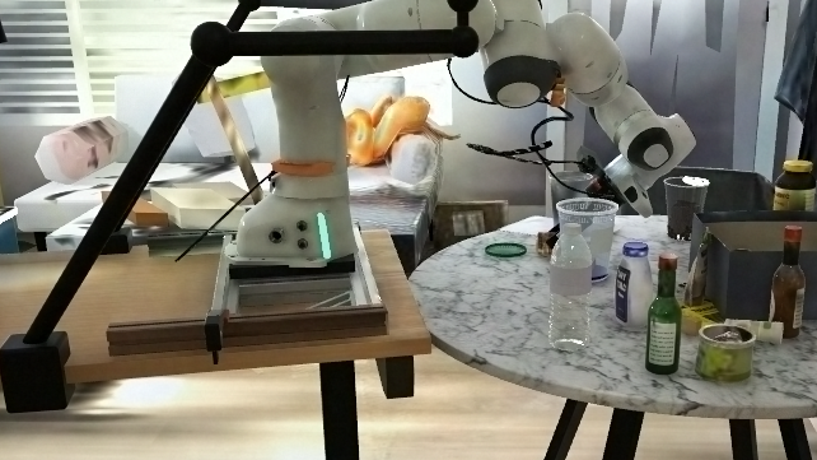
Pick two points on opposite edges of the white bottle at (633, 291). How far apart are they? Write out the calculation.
Physical span ≈ 11.7 cm
Edge pixels: (633, 257), (633, 327)
Span in pixels = 327 − 257 = 70 px
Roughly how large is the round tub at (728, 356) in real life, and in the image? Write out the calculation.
Physical span ≈ 7.6 cm
Edge pixels: (697, 350), (751, 356)
Span in pixels = √((751 − 697)² + (356 − 350)²) = 54 px
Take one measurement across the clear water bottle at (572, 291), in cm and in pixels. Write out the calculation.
Physical span ≈ 6.4 cm
Edge pixels: (550, 291), (591, 292)
Span in pixels = √((591 − 550)² + (292 − 291)²) = 41 px
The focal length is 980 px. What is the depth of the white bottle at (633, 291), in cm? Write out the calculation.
Distance = focal length × physical span / span in pixels = 980 × 11.7 / 70 = 163.8 cm
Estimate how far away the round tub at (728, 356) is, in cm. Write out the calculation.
Distance = focal length × physical span / span in pixels = 980 × 7.6 / 54 = 137.9 cm
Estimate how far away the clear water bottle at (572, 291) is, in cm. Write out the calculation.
Distance = focal length × physical span / span in pixels = 980 × 6.4 / 41 = 153.0 cm
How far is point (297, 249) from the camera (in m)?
1.616
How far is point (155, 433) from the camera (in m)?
2.924
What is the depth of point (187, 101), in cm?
116.7
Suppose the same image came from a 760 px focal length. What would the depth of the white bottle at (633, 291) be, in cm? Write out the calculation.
Distance = focal length × physical span / span in pixels = 760 × 11.7 / 70 = 127.0 cm
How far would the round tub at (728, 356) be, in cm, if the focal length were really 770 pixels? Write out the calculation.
Distance = focal length × physical span / span in pixels = 770 × 7.6 / 54 = 108.4 cm
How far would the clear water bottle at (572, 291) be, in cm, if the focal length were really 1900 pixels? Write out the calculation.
Distance = focal length × physical span / span in pixels = 1900 × 6.4 / 41 = 296.6 cm
